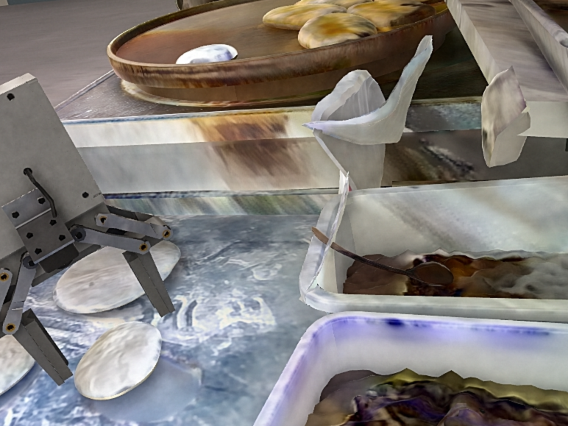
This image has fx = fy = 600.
Give me the range from the camera to the spot at pixel [352, 131]. (in inches) Answer in a sentence.
I'd say 22.0 in.
Give me the range from the camera to the white bag @ [358, 119]. (in inches) Answer in a sentence.
I'd say 20.2 in.
Give me the range from the camera to the spot at pixel [209, 217]. (in inches) Answer in a sentence.
I'd say 31.9 in.
Give me the range from the camera to the white dough @ [105, 359]. (in inches) Answer in a sentence.
I'd say 21.9 in.
Give me the range from the camera to the spot at pixel [513, 411]. (in inches) Answer in a sentence.
I'd say 14.7 in.
Give me the range from the camera to the spot at pixel [296, 43]. (in inches) Answer in a sentence.
I'd say 33.6 in.
distance from camera to the spot at pixel [437, 201]? (in inches) Answer in a sentence.
The depth is 21.5 in.
